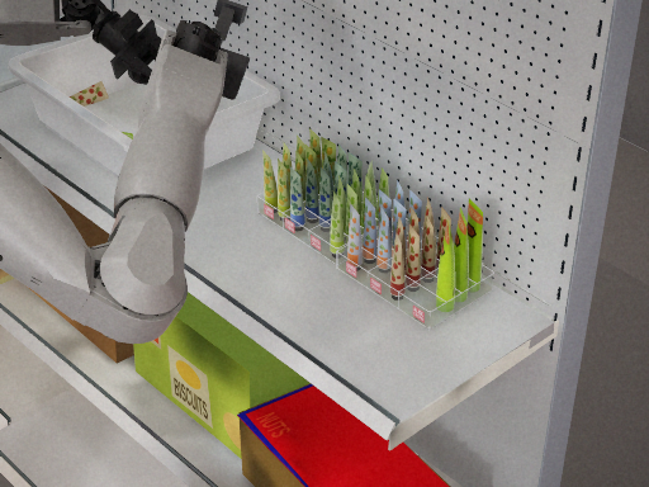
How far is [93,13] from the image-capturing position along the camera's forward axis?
95.58 inches

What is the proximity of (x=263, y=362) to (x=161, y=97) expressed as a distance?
733 millimetres

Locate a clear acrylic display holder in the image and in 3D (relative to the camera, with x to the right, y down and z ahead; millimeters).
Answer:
(429, 311), at (160, 104, 2187)

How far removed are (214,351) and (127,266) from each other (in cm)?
87.1

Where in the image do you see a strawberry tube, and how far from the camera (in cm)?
(429, 259), 226.2 cm

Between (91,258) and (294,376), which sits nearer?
(91,258)

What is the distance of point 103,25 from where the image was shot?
241.4 centimetres

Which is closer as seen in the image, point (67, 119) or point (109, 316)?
point (109, 316)

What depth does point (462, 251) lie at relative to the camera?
219.0cm

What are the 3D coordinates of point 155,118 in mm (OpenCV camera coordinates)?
(-219, -162, 1857)

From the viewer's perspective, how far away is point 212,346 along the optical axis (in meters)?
2.52

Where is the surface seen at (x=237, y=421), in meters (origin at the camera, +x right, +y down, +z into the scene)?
(-0.155, 0.318, 2.555)

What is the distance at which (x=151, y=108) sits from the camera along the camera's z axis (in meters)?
1.88

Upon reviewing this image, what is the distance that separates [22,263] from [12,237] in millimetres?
32

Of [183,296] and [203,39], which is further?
[203,39]

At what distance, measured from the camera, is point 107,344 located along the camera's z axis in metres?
2.81

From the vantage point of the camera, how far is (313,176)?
2.37 m

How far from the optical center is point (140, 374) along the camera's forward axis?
2782mm

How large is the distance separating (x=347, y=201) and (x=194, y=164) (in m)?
0.54
